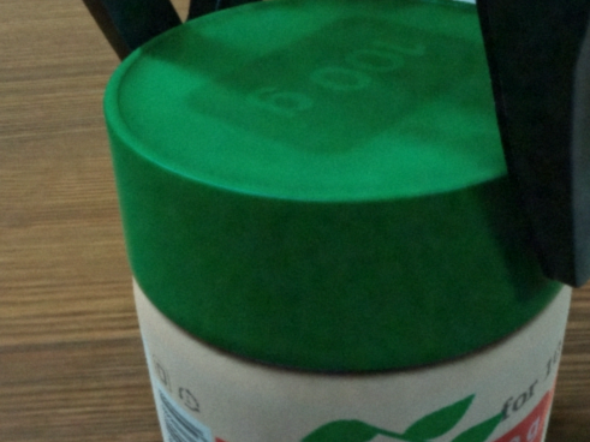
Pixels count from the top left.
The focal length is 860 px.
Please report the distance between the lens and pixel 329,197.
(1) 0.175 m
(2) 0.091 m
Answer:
(2) 0.091 m
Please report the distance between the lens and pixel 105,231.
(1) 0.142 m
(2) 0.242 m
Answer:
(2) 0.242 m
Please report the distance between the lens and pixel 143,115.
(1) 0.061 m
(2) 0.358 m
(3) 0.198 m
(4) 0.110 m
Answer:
(4) 0.110 m
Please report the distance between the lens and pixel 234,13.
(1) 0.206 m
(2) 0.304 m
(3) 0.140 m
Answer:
(3) 0.140 m
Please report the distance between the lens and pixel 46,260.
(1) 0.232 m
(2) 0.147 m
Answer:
(1) 0.232 m
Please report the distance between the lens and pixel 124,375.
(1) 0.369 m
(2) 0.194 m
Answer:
(2) 0.194 m
